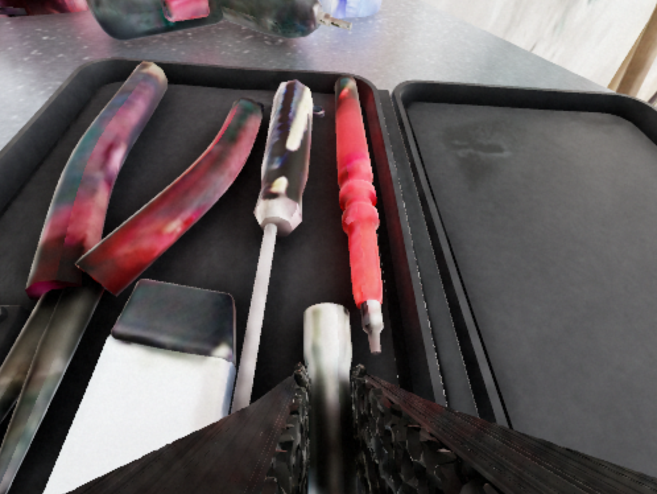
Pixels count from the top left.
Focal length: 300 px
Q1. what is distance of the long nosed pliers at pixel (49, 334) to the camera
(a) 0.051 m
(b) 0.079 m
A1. b

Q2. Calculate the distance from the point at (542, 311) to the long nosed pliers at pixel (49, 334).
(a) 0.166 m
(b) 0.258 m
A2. a

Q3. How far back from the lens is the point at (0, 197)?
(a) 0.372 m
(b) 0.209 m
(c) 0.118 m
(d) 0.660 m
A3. c

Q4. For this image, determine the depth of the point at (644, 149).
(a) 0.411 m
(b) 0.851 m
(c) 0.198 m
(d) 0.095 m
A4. c

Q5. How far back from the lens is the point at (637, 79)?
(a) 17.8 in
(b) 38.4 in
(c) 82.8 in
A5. a

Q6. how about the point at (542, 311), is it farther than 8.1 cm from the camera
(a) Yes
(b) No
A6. a

